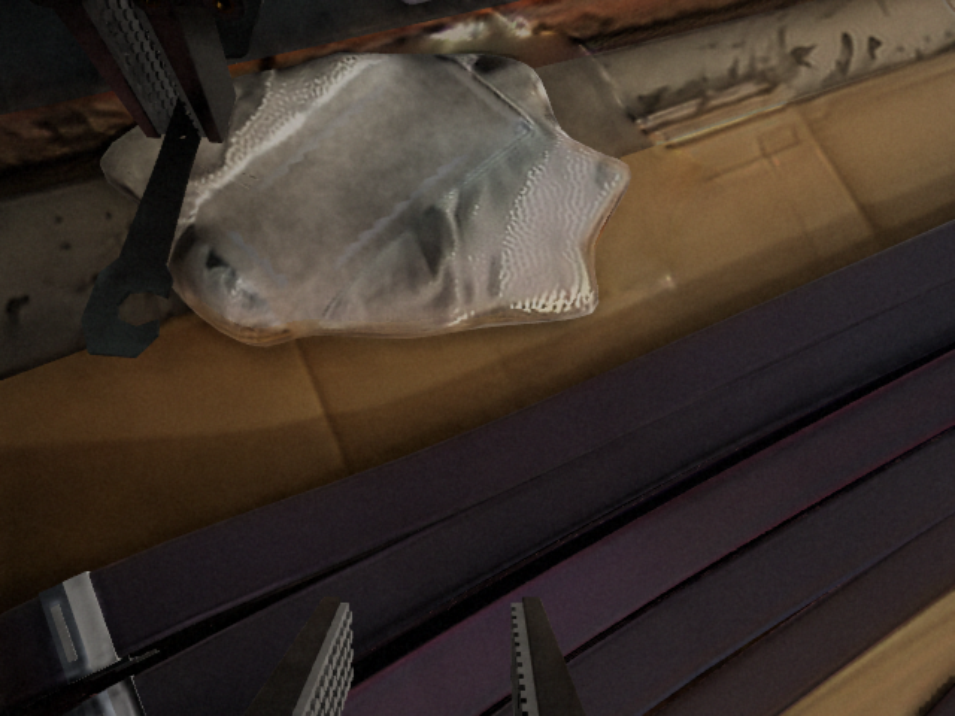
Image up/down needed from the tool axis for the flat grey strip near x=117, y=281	up
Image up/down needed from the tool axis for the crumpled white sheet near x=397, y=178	up
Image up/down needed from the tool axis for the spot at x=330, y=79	up
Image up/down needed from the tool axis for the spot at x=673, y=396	up
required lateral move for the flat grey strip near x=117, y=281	left
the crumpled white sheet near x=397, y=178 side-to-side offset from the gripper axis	left: 3 cm
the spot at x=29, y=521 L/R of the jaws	left
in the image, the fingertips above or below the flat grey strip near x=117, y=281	below
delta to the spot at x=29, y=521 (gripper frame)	left: 20 cm / down: 2 cm / forward: 14 cm
